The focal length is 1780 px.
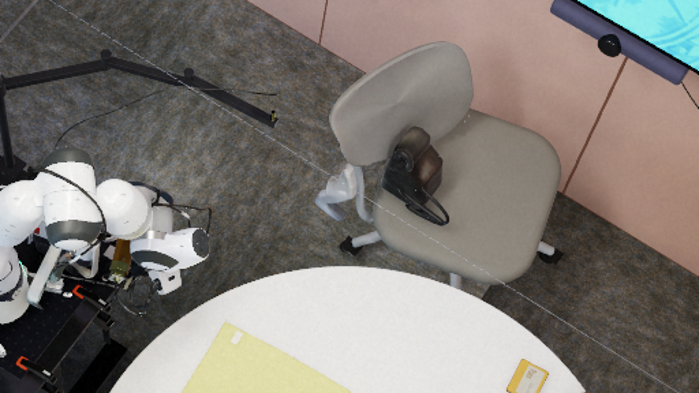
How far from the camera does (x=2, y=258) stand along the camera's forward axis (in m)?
3.912

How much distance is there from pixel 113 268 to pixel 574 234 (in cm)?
182.1

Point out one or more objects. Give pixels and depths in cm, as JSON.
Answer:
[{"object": "bag", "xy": [419, 173], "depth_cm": 473.3}, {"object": "chair", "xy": [490, 221], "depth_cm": 489.5}]

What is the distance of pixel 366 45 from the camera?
5.503 meters

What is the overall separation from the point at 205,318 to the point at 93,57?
1416 mm

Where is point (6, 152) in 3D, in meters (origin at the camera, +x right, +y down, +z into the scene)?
(-0.844, -0.109, 4.367)

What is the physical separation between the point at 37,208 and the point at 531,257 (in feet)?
5.384

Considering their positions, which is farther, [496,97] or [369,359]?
[496,97]

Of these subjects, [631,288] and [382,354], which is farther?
[631,288]

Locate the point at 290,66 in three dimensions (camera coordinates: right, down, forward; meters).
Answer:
(-0.188, -0.413, 5.624)

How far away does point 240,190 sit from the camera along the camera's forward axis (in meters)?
5.415

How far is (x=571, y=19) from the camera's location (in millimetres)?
4577

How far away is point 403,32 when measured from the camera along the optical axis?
531.8 centimetres

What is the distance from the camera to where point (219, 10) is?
5.690 m

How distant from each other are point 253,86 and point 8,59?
765mm

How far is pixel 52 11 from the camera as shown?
5628mm

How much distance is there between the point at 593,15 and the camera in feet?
14.959

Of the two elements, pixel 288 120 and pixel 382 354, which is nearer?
pixel 382 354
